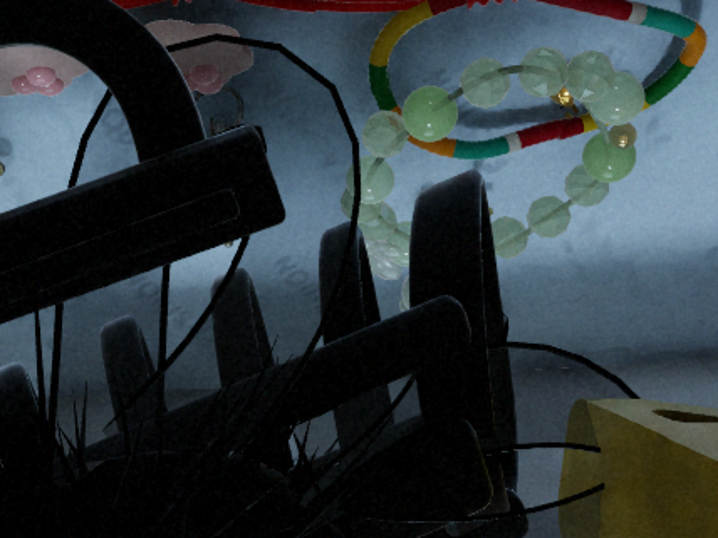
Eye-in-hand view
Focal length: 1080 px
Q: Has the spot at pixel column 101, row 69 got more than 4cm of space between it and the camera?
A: Yes
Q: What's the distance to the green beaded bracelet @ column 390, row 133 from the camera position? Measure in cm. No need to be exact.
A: 16cm
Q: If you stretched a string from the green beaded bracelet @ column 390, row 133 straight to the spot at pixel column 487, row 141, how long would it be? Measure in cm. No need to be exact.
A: 2cm
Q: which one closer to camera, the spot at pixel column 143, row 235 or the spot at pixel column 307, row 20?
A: The spot at pixel column 143, row 235
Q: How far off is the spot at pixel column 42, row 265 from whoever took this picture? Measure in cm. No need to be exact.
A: 8cm
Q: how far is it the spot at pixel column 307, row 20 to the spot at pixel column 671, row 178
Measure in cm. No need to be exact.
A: 7cm
